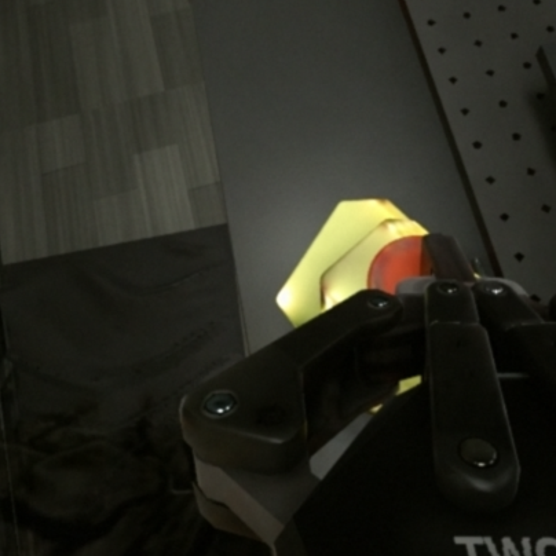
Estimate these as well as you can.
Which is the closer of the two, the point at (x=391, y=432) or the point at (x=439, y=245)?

point at (x=391, y=432)

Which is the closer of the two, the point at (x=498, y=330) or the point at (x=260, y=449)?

point at (x=260, y=449)

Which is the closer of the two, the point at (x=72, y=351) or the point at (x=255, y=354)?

point at (x=255, y=354)

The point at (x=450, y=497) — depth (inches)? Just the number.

2.8

